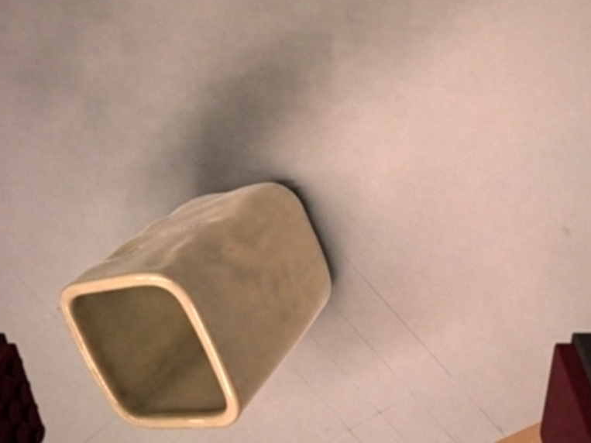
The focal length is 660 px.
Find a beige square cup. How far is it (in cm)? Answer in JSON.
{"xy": [138, 311], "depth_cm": 33.9}
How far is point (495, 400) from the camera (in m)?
0.364
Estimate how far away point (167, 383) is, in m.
0.336
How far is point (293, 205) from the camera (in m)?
0.347
